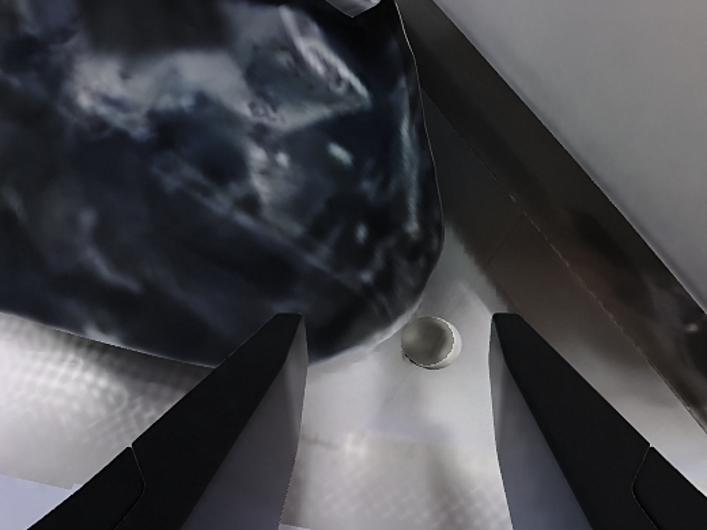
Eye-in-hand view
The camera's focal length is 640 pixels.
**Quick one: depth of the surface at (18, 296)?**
The surface at (18, 296) sits about 14.8 cm away.

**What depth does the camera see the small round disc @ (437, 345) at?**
That's 15.9 cm.

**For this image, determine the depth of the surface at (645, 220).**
Roughly 10.2 cm.

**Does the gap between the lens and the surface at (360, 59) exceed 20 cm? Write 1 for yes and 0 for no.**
0

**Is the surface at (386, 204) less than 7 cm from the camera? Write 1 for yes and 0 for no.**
0

